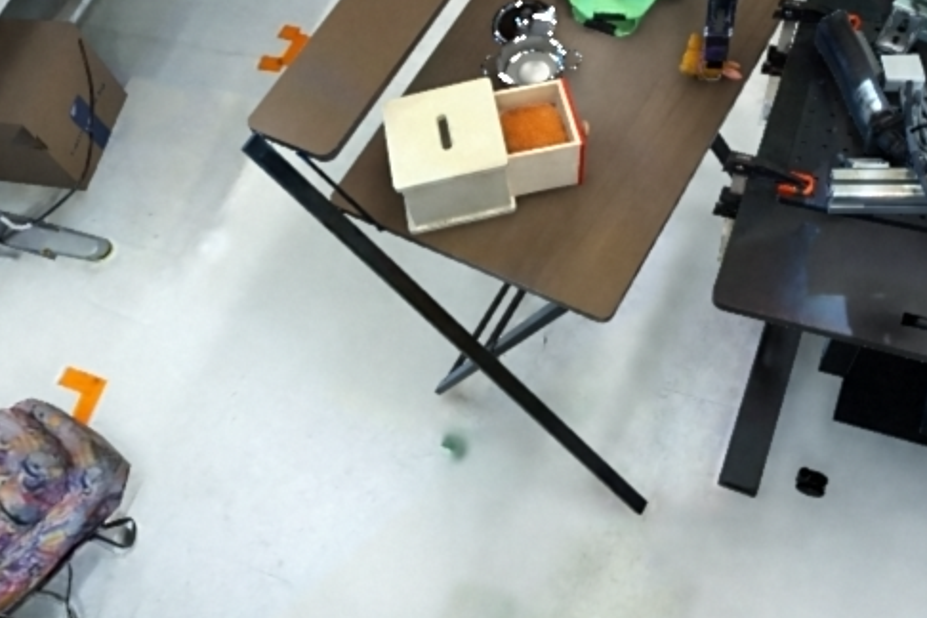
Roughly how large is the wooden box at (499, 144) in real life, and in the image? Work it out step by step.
Physical size: about 27.5 cm
Edge pixels: (391, 169), (588, 125)
Size in pixels = sqrt((588 - 391)^2 + (169 - 125)^2) = 202 px
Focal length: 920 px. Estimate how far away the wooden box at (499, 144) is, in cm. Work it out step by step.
Distance from the camera = focal length * physical size / size in pixels = 920 * 27.5 / 202 = 125.2 cm
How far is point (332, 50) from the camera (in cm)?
128.1
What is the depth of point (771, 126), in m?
1.201
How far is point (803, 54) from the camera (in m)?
1.242
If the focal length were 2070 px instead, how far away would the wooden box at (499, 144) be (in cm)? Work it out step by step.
Distance from the camera = focal length * physical size / size in pixels = 2070 * 27.5 / 202 = 281.8 cm
